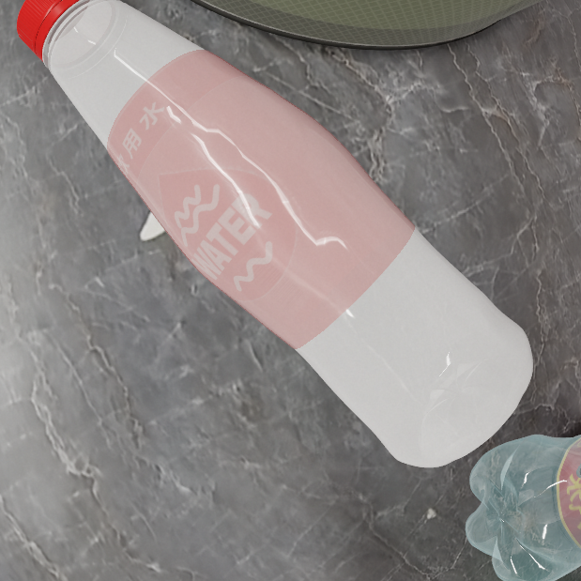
The distance between the lens and the plastic bottle at (x=285, y=245) is 0.12 m.
Of the surface at (x=304, y=439) and the surface at (x=30, y=202), the one nearer the lens is the surface at (x=30, y=202).
Given the surface at (x=77, y=363) and the surface at (x=443, y=567), the farther one from the lens is the surface at (x=443, y=567).
The segment joining the surface at (x=77, y=363) and the surface at (x=522, y=193) has a length of 0.19 m.
From the camera's viewpoint, the closer of the surface at (x=105, y=305) and the surface at (x=522, y=193) is the surface at (x=105, y=305).
Measured from the camera, the surface at (x=212, y=420) is 0.17 m away.
